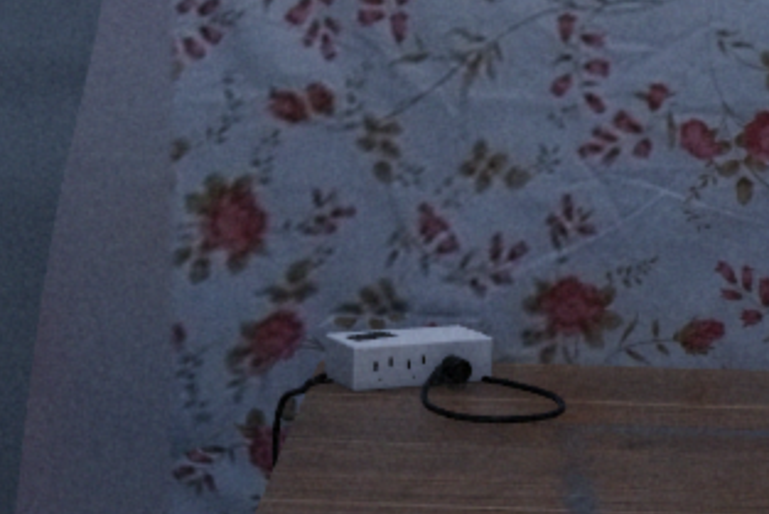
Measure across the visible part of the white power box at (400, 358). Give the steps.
True span ~ 15.1 cm
Endpoints: (324, 363), (491, 353)
Span in the image = sqrt((491 - 324)**2 + (363 - 353)**2) = 167 px
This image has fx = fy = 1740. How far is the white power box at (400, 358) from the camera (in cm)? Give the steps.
Depth = focal length * true span / span in the image = 1740 * 15.1 / 167 = 157.3 cm
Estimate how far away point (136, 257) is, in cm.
168.4
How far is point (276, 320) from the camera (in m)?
1.689
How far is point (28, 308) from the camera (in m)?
2.388
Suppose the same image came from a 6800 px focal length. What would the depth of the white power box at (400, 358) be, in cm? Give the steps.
Depth = focal length * true span / span in the image = 6800 * 15.1 / 167 = 614.9 cm
